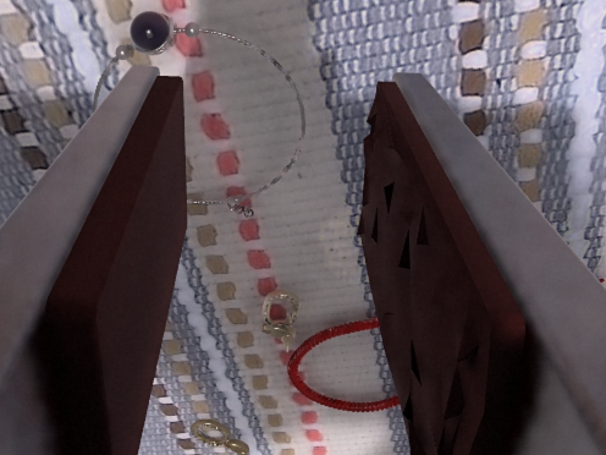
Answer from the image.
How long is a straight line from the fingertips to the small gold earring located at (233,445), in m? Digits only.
0.221
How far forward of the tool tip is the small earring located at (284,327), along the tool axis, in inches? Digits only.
3.8
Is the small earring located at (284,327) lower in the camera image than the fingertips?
Yes
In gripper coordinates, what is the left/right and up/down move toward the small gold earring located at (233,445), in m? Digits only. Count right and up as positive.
[-0.011, -0.192]
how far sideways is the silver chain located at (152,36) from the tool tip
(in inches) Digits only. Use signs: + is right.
-1.1
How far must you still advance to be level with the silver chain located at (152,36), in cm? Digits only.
7.4
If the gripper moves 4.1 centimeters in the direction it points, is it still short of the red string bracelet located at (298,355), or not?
Yes
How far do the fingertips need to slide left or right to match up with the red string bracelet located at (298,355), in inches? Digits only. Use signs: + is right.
0.5
